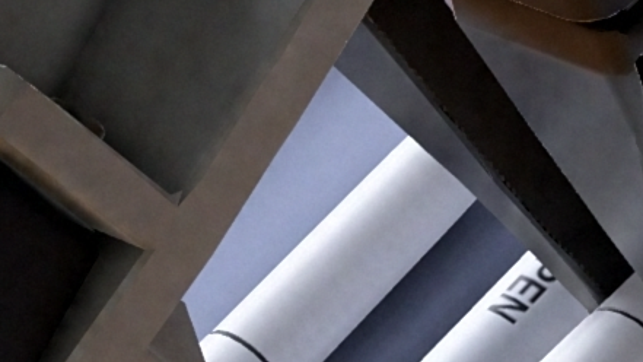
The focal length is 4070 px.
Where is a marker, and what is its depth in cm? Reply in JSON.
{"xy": [355, 245], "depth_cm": 48.2}
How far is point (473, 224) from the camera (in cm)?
49.7
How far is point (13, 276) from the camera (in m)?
0.310
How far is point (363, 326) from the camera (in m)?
0.489
